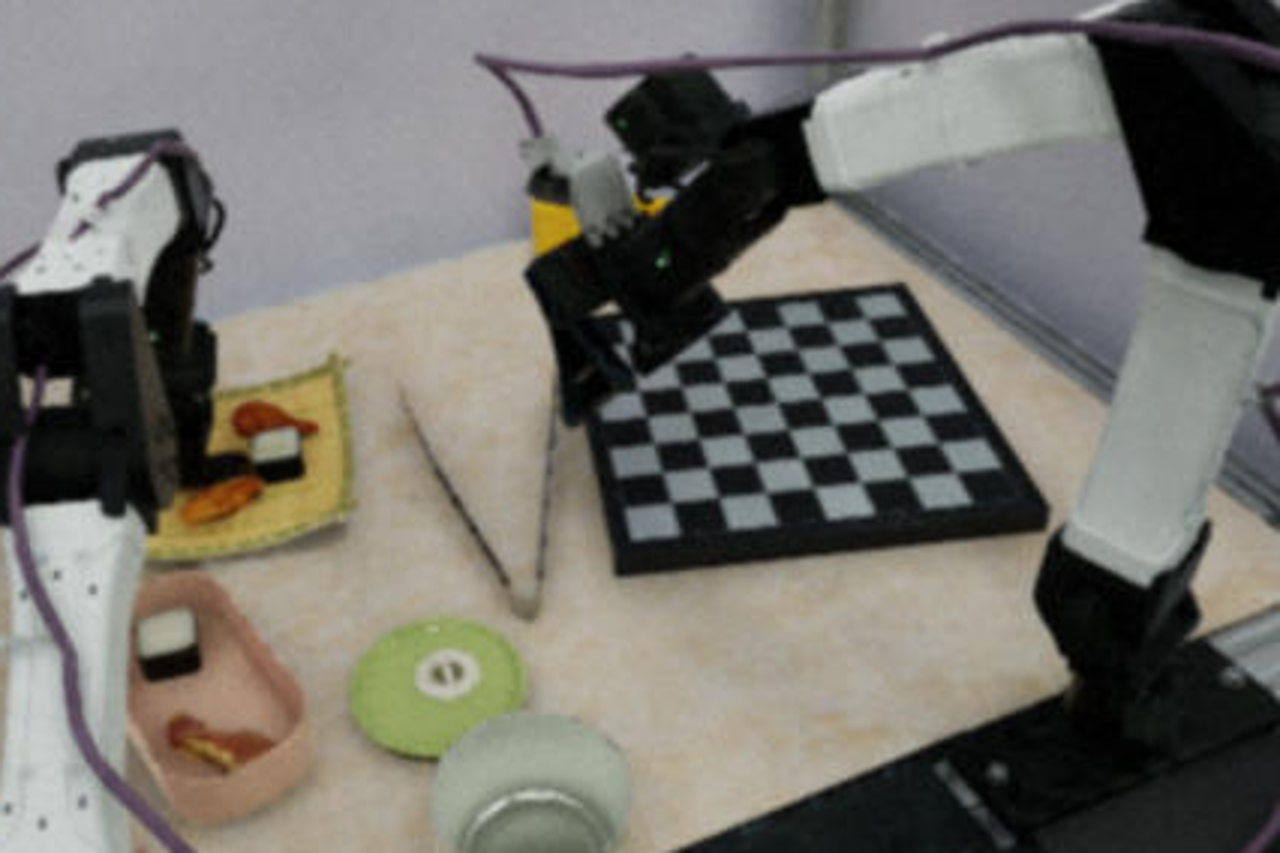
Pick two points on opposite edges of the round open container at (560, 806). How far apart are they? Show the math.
Actual size: about 10.8 cm
Edges: (433, 835), (633, 828)
Size in the image = sqrt((633 - 433)^2 + (835 - 828)^2) = 200 px
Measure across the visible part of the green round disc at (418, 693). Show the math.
Actual size: about 11.7 cm
Edges: (361, 729), (507, 638)
Size in the image = sqrt((507 - 361)^2 + (729 - 638)^2) = 172 px
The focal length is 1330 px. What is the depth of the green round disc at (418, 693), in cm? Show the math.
Depth = focal length * actual size / size in the image = 1330 * 11.7 / 172 = 90.5 cm
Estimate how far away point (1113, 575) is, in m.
0.716
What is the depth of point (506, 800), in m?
0.805
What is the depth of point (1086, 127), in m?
0.618
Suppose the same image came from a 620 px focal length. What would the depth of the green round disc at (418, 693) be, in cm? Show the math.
Depth = focal length * actual size / size in the image = 620 * 11.7 / 172 = 42.2 cm
